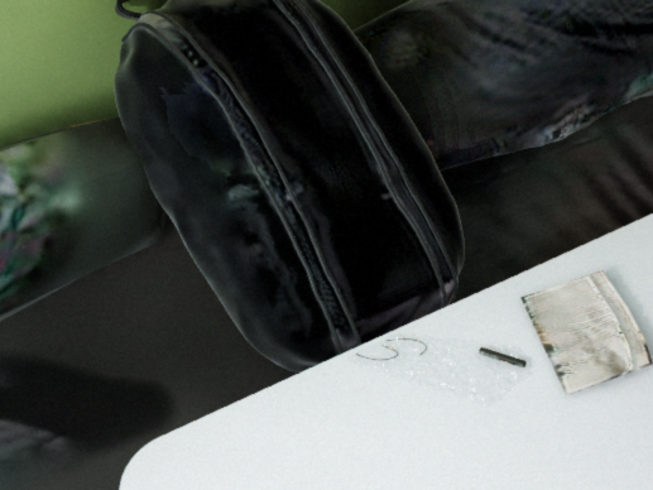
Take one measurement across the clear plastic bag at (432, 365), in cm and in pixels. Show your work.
Real span ≈ 21.9 cm
Edges: (354, 352), (521, 380)
Span in pixels = √((521 − 354)² + (380 − 352)²) = 169 px
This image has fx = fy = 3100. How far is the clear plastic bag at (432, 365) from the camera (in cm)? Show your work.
Distance = focal length × real span / span in pixels = 3100 × 21.9 / 169 = 401.7 cm
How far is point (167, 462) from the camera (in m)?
3.927
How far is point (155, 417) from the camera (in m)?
4.230
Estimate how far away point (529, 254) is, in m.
4.393
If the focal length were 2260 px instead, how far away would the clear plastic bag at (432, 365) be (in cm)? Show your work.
Distance = focal length × real span / span in pixels = 2260 × 21.9 / 169 = 292.9 cm
